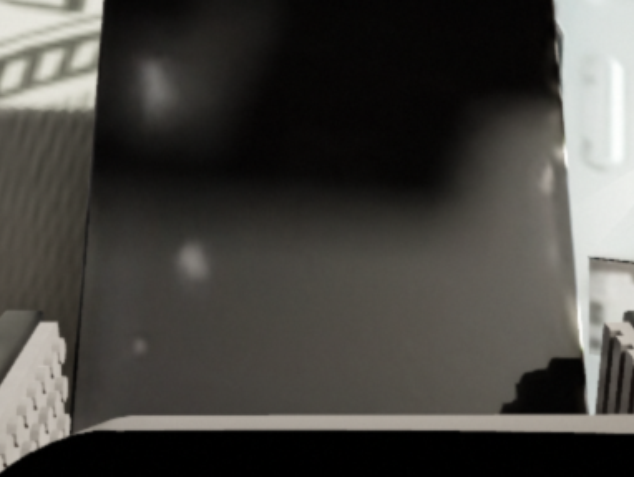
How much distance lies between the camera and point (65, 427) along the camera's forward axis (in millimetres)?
122

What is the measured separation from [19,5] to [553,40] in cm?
12.4

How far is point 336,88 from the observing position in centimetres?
14.2

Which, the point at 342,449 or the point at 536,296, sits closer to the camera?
the point at 342,449

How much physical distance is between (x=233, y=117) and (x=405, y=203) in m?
0.027

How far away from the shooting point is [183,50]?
0.142 metres

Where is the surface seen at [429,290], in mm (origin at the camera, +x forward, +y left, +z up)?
(133, -15, -7)

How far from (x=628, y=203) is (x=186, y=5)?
0.094 meters

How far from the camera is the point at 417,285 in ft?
0.438

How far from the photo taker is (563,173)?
14.0 cm

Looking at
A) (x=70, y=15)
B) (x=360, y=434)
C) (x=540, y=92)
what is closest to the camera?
(x=360, y=434)

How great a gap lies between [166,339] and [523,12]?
7.2 centimetres

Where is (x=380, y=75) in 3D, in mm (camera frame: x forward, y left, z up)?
(143, -9, 24)

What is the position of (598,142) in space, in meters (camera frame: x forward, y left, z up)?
(0.191, -0.054, 0.019)

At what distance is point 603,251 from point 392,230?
6.5cm

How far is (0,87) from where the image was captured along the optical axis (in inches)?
8.19

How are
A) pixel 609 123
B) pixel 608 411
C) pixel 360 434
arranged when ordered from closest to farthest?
pixel 360 434 < pixel 608 411 < pixel 609 123

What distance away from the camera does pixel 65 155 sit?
8.02 inches

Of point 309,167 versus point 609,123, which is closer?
point 309,167

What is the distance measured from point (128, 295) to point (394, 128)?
0.044 metres

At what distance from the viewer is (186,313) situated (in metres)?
0.130

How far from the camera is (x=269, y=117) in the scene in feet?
0.458

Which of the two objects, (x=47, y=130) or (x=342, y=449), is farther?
(x=47, y=130)
